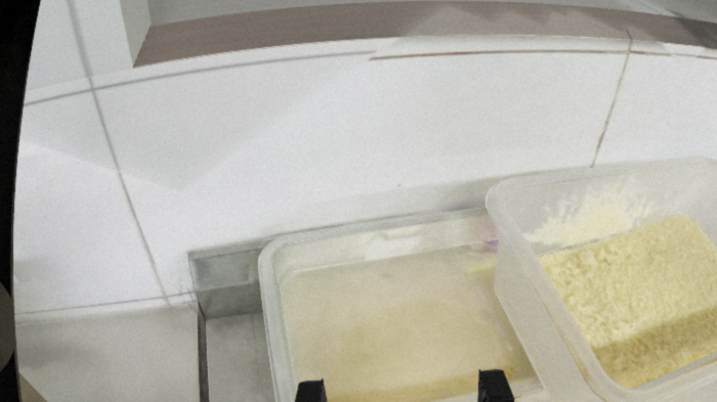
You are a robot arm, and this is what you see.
what sideways move puts the gripper in line with the spot at column 623, row 393 in millimetres? Answer: right: 160 mm
Along the gripper's pointing direction, would the spot at column 623, row 393 lie beyond a 160 mm advance? Yes or no? Answer: no
Per the end effector's camera, does it need to go up or down to point at the spot at column 623, row 393? Answer: down
